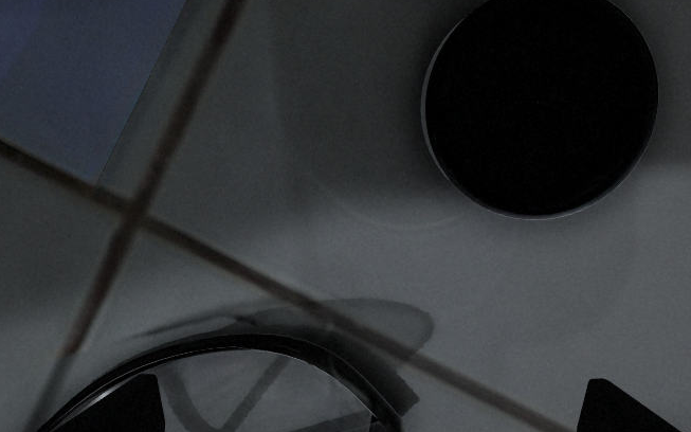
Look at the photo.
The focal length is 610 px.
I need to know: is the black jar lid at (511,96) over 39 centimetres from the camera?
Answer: No
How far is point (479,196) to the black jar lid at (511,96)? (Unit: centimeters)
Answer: 3.2
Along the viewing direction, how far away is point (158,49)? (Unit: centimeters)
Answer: 18.3
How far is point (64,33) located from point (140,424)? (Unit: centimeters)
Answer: 12.8
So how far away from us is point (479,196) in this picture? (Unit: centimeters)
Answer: 17.8
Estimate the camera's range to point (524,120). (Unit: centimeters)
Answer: 18.3
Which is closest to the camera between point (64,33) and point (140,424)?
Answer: point (140,424)
